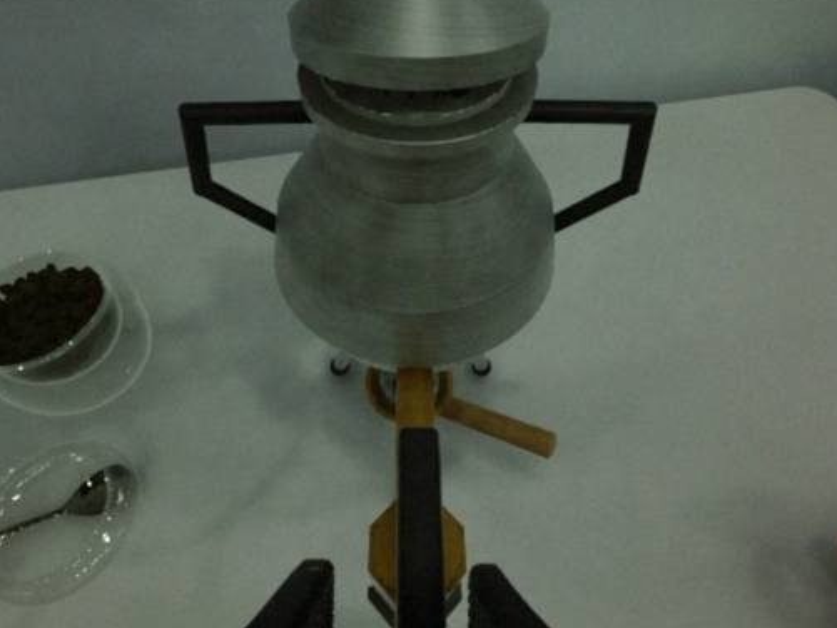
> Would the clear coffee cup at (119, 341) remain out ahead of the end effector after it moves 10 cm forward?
yep
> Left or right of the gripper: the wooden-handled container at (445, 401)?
right
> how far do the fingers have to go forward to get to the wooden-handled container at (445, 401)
21 cm
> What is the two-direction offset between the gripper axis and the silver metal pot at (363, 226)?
left 1 cm; up 8 cm
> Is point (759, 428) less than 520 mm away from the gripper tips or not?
yep
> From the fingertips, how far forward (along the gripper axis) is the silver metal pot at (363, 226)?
6 cm
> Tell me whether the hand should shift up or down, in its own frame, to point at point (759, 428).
down
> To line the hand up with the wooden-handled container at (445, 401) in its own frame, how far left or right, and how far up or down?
right 3 cm; down 2 cm
